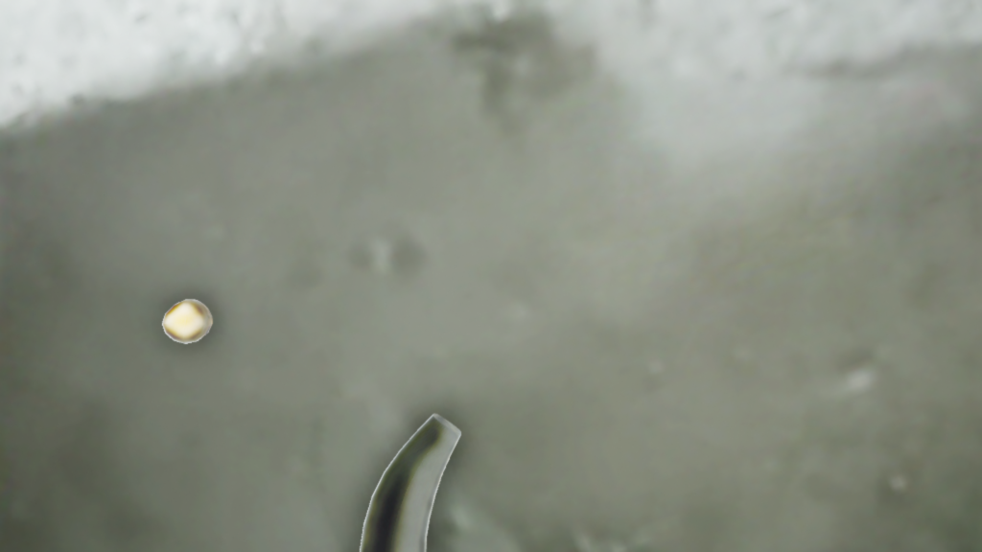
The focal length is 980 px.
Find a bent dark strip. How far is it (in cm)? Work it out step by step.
Pixel: (389, 503)
Edge pixels: (381, 477), (435, 493)
Size in the image = √((435 - 381)² + (493 - 477)²) = 56 px
Physical size ≈ 1.5 cm
Depth = focal length · physical size / size in the image = 980 · 1.5 / 56 = 26.2 cm
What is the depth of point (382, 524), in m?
0.258
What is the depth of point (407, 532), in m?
0.258
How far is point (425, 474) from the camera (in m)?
0.256
